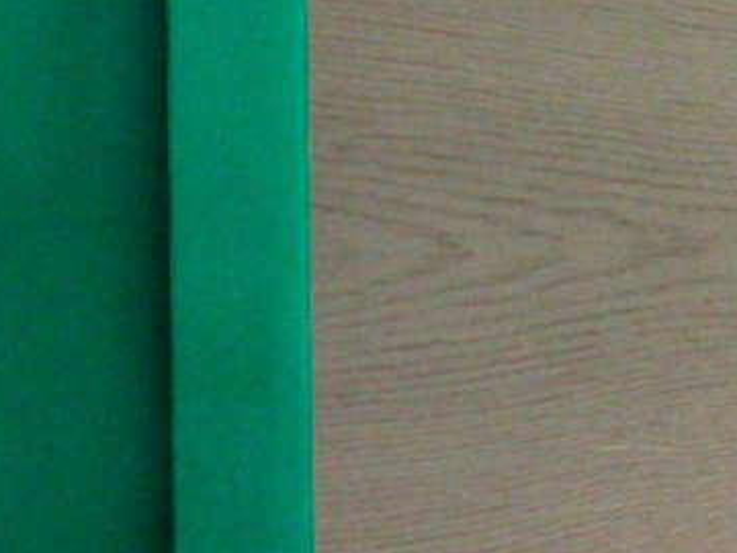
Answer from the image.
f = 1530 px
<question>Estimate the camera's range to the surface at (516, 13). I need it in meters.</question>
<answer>Estimated at 0.696 meters.</answer>
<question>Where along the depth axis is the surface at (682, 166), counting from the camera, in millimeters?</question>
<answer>About 767 millimeters.</answer>
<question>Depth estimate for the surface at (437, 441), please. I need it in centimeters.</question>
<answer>About 66.4 centimeters from the camera.</answer>
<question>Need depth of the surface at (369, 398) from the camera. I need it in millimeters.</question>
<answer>Close to 641 millimeters.</answer>
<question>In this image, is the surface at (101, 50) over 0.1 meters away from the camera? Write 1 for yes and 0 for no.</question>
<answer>1</answer>
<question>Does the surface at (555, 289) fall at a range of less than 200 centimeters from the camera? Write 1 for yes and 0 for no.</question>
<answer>1</answer>
